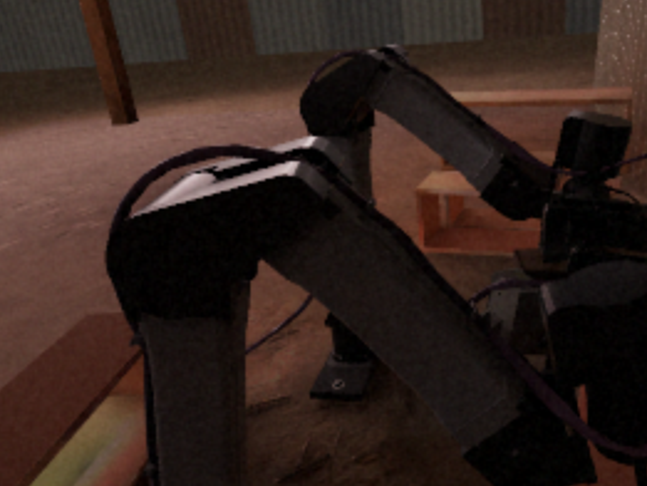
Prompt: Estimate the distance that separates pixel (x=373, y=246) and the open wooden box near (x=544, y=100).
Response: about 98.3 centimetres

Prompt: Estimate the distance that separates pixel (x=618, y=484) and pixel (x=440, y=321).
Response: about 22.1 centimetres

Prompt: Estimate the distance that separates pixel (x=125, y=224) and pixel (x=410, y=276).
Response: about 15.6 centimetres

